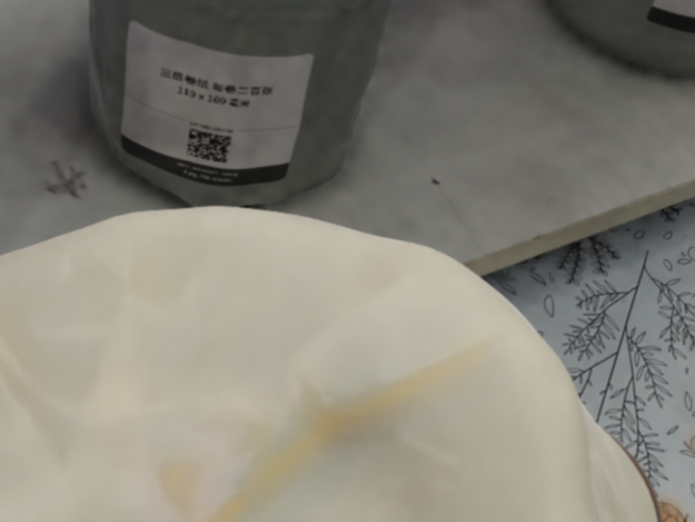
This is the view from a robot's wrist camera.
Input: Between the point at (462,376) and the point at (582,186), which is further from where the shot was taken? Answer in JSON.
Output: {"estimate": "point at (582,186)"}
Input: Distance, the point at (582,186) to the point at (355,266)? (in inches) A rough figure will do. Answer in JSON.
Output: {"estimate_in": 16}
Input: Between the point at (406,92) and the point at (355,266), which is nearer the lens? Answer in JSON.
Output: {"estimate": "point at (355,266)"}
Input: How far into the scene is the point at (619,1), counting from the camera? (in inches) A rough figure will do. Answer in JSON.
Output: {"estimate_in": 23}
